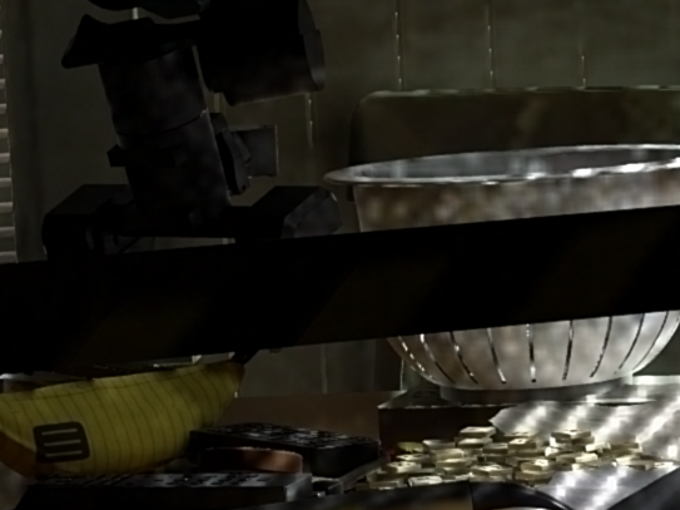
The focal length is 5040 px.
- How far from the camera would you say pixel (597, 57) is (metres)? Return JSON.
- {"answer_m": 4.30}
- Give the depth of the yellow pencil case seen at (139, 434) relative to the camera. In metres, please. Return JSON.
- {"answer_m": 3.24}
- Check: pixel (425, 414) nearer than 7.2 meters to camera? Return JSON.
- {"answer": true}
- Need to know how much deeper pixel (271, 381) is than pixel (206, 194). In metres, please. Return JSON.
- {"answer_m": 1.35}
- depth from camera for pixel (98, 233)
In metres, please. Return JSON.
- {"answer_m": 3.05}
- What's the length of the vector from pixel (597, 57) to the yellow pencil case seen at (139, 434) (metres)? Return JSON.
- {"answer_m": 1.15}
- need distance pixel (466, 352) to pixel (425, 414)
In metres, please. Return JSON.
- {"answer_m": 0.06}
